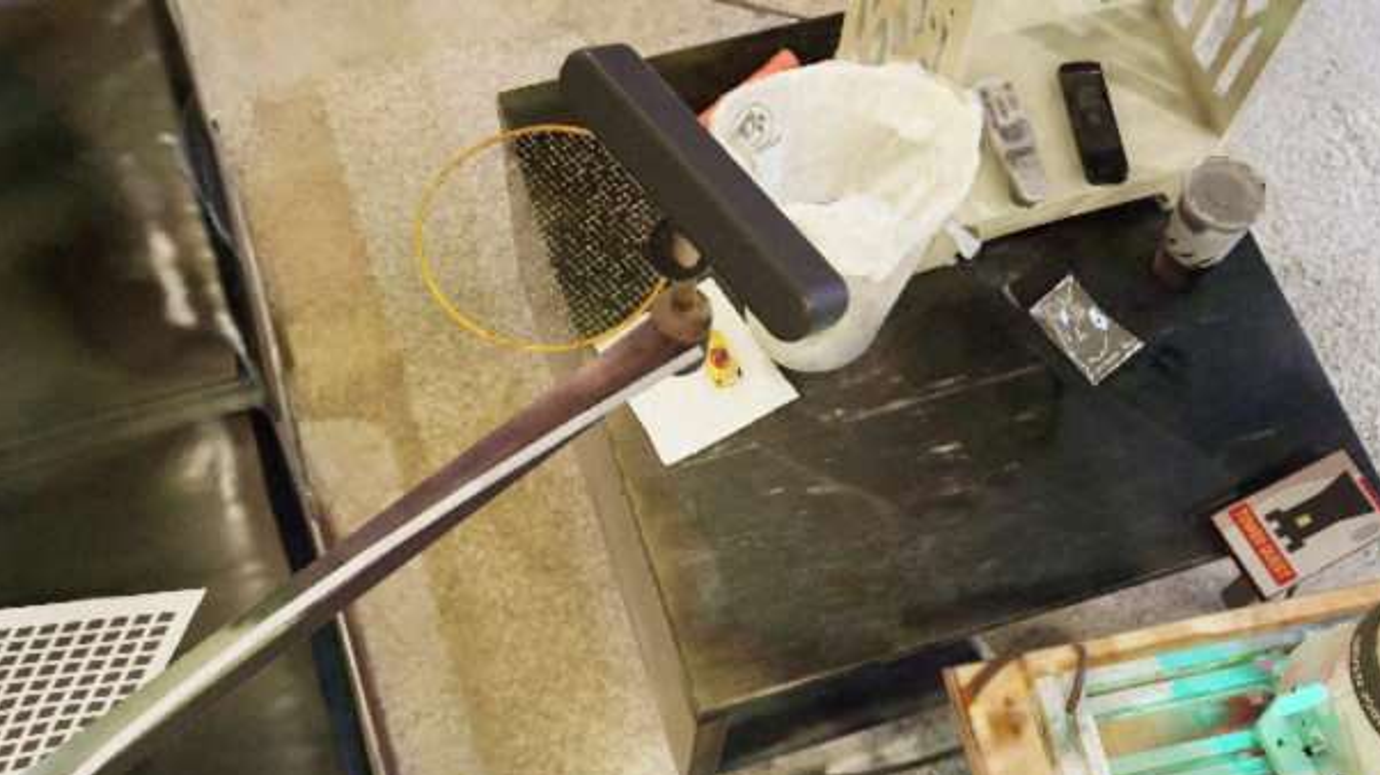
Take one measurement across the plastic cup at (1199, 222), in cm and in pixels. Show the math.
Real size ~ 7.8 cm
Edge pixels: (1172, 213), (1242, 238)
Size in pixels = sqrt((1242 - 1172)**2 + (238 - 213)**2) = 74 px
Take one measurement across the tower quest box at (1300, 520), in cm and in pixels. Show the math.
Real size ~ 10.8 cm
Edge pixels: (1279, 479), (1326, 568)
Size in pixels = sqrt((1326 - 1279)**2 + (568 - 479)**2) = 101 px
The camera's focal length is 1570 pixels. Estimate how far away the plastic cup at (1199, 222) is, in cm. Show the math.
Distance from the camera = focal length * real size / size in pixels = 1570 * 7.8 / 74 = 165.5 cm
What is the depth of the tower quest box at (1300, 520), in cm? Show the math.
Distance from the camera = focal length * real size / size in pixels = 1570 * 10.8 / 101 = 167.9 cm
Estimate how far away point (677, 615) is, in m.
1.634
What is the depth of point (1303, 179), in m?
2.336
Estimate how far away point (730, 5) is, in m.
2.432
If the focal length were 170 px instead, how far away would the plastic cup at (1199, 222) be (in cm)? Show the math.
Distance from the camera = focal length * real size / size in pixels = 170 * 7.8 / 74 = 17.9 cm
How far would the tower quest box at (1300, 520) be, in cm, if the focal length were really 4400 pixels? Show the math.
Distance from the camera = focal length * real size / size in pixels = 4400 * 10.8 / 101 = 470.5 cm
